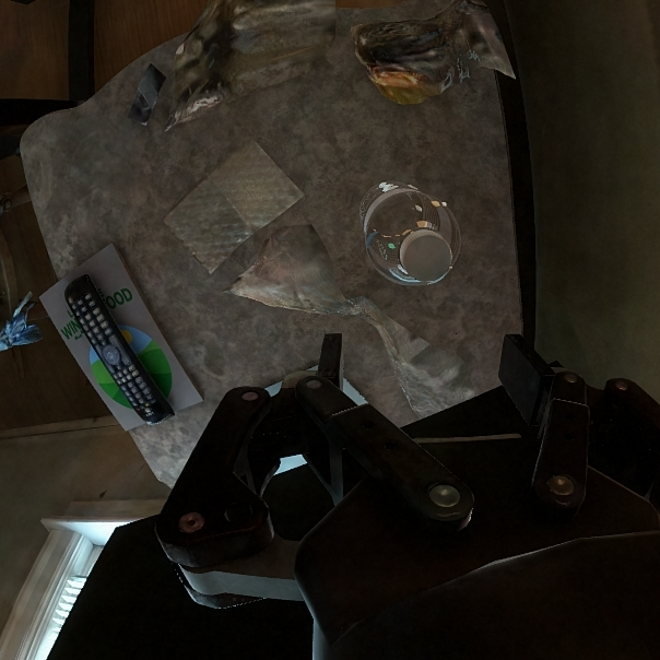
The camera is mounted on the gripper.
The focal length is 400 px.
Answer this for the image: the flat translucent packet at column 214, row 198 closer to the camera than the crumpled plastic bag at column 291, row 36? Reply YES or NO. NO
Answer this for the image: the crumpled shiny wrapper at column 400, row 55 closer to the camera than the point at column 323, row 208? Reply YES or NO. YES
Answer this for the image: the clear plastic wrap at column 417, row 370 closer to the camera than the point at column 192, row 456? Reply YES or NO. NO
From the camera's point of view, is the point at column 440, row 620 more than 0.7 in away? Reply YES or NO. YES
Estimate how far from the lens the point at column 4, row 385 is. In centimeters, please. 119.7 cm
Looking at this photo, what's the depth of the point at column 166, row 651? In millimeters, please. 246 mm
